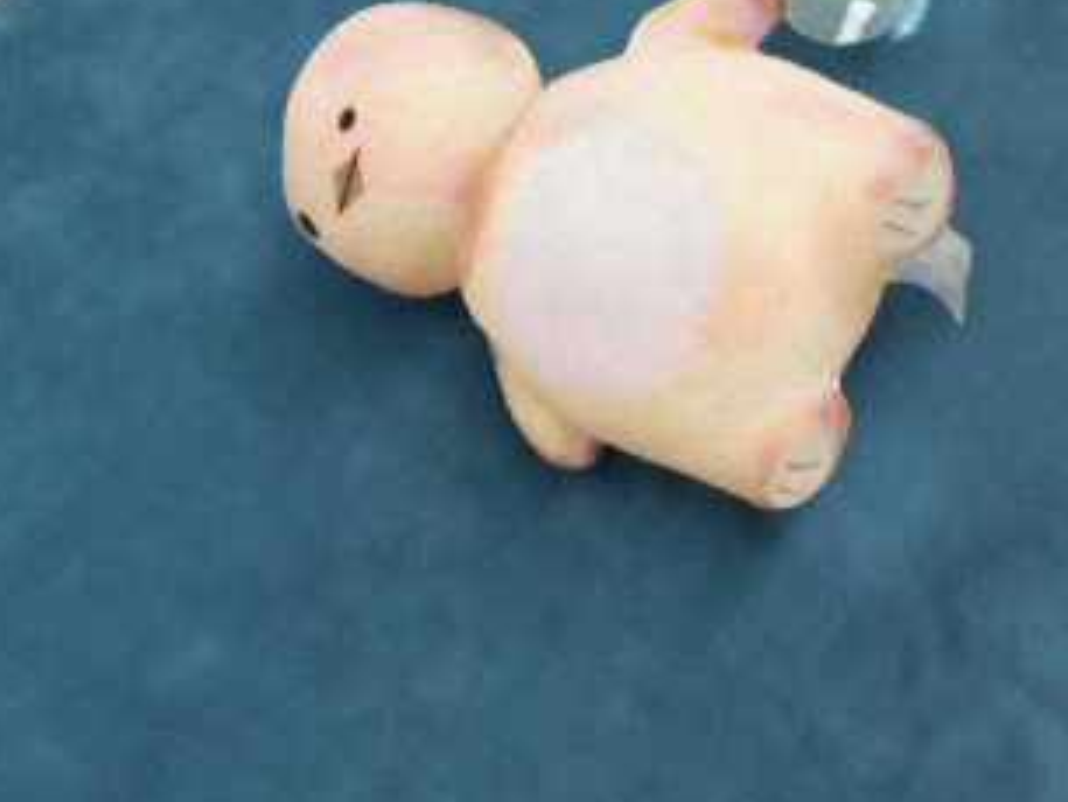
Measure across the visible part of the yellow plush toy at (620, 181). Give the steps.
Actual size ~ 16.9 cm
Edge pixels: (430, 3), (840, 387)
Apparent size = sqrt((840 - 430)**2 + (387 - 3)**2) = 562 px
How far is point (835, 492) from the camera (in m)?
0.377
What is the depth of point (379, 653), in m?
0.368
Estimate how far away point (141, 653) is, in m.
0.373
